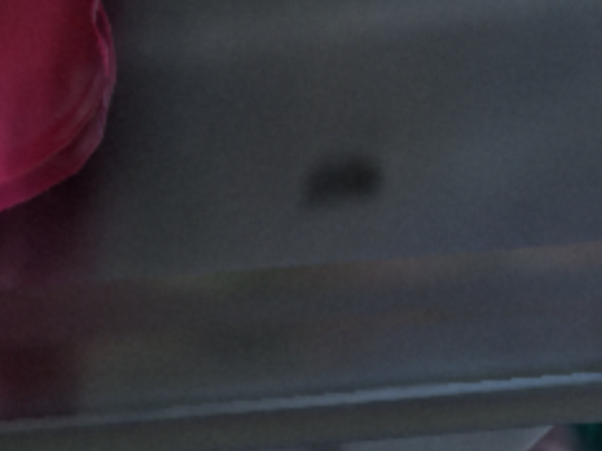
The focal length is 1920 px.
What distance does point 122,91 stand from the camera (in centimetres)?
26.5

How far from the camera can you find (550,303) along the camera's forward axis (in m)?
0.25

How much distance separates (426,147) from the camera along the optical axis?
0.26 meters

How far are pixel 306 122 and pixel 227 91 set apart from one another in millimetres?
12

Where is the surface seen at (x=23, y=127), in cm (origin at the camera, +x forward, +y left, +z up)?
(24.0, 3.5, 1.2)

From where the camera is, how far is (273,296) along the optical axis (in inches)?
10.06

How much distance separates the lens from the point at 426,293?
25.5 cm

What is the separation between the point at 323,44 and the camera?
0.877 feet

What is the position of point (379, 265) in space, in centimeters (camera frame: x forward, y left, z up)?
(25.8, -1.0, -0.5)

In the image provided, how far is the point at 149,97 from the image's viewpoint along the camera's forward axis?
265 millimetres

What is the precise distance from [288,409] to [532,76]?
58 millimetres

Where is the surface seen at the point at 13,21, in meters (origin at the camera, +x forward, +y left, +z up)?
(0.242, 0.036, 0.026)

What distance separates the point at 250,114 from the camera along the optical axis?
10.40 inches

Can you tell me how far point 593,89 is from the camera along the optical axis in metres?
0.27

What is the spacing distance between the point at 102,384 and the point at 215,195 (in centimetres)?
3.2

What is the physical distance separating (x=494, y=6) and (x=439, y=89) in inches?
0.58

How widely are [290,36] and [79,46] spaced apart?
0.04 m
